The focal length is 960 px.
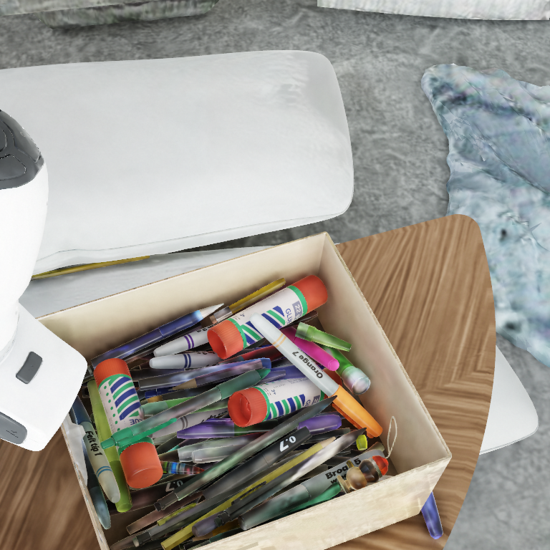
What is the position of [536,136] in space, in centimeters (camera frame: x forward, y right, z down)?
(156.0, 42.5, -22.5)

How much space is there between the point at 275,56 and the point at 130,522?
88.3cm

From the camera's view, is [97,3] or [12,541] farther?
[97,3]

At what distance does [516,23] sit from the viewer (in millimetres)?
1792

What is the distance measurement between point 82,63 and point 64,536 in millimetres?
808

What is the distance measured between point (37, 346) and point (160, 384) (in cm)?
16.4

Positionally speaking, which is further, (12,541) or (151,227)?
(151,227)

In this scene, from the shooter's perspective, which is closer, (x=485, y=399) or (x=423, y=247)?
(x=485, y=399)

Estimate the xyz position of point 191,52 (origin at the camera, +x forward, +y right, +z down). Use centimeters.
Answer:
(170.7, -14.8, -39.6)

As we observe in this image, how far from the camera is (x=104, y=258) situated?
47.65 inches

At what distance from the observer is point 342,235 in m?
1.486

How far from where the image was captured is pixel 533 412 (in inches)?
48.74

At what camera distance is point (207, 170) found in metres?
1.225

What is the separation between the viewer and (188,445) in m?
0.696

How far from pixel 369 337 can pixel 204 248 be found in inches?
30.15

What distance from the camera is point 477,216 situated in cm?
148.3

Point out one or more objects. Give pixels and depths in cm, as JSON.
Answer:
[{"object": "pen", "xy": [252, 375], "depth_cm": 70.6}, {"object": "glue stick", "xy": [230, 332], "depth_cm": 72.0}]

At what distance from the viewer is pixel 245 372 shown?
2.329 ft
